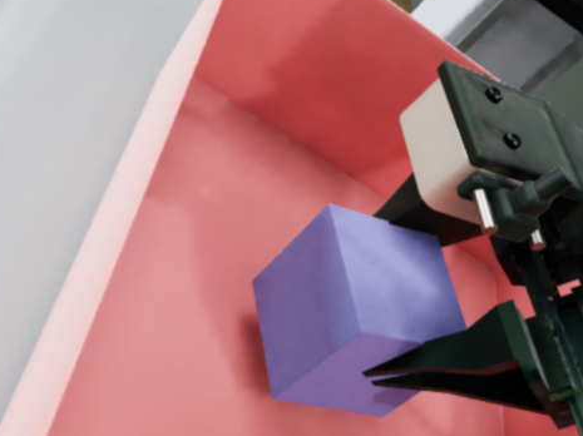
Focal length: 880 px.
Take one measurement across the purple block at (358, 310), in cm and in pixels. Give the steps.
Real size ≈ 8.3 cm
Opposite edges: (342, 410), (374, 216)
Apparent size = √((374 - 342)² + (410 - 216)²) = 197 px
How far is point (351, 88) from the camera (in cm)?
47.5
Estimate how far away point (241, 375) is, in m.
0.375
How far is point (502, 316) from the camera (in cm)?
30.4
